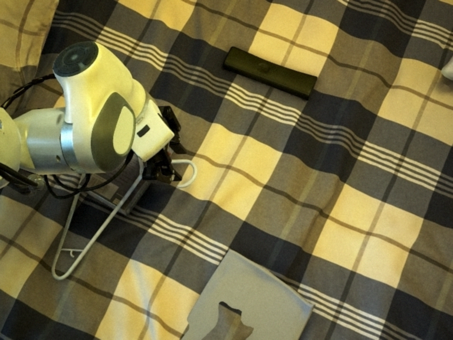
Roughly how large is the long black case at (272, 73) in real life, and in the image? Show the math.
Physical span ≈ 18.9 cm
Opposite edges: (226, 56), (313, 89)
Span in the image = sqrt((313 - 226)^2 + (89 - 56)^2) = 93 px
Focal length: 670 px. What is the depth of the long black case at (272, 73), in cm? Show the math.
Depth = focal length * physical span / span in the image = 670 * 18.9 / 93 = 136.2 cm
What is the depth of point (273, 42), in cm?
138.7
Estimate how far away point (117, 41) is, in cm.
139.3
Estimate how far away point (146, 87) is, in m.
1.349
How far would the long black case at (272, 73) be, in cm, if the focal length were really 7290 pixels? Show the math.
Depth = focal length * physical span / span in the image = 7290 * 18.9 / 93 = 1481.5 cm
